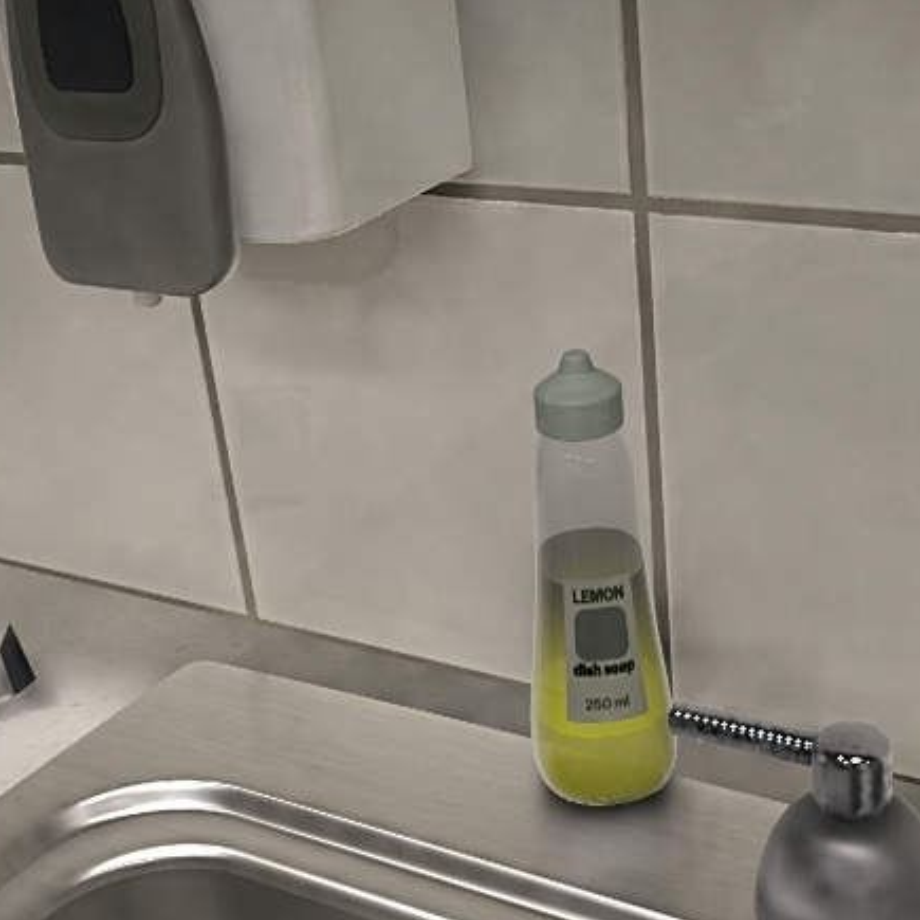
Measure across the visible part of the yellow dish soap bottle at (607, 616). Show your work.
True span ≈ 4.1 cm
Opposite edges: (535, 622), (655, 613)
Apparent span = √((655 - 535)² + (622 - 613)²) = 120 px
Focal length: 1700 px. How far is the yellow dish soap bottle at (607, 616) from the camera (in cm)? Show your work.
Depth = focal length · true span / apparent span = 1700 · 4.1 / 120 = 58.1 cm
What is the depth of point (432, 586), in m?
0.684
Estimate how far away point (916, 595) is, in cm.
56.6
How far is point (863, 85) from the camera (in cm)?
49.8
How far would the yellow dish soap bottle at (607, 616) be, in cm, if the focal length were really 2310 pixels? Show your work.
Depth = focal length · true span / apparent span = 2310 · 4.1 / 120 = 78.9 cm
